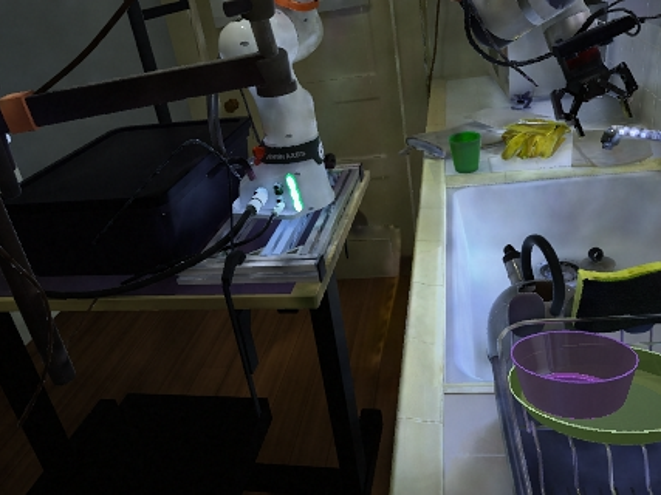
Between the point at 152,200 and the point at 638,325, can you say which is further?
the point at 152,200

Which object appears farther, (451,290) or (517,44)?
(517,44)

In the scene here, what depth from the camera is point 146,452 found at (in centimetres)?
174.2

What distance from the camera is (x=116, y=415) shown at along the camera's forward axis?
1.91 metres

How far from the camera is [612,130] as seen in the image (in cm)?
94.4

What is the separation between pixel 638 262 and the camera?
1.29 meters

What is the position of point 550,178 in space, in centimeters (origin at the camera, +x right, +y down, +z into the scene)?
(51.0, -16.0, 137.5)

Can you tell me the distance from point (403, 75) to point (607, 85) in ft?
4.33

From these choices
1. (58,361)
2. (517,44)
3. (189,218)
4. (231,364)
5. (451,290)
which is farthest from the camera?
(231,364)

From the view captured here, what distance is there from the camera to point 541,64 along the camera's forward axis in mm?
1817

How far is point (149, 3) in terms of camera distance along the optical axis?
7.944 ft

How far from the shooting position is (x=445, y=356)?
0.85m

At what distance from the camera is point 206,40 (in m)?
2.50

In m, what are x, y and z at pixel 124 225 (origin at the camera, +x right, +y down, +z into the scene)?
(-0.381, -0.042, 1.107)

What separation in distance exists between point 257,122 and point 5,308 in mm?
1634

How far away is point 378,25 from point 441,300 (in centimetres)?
169.6

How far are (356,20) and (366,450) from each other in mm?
1614
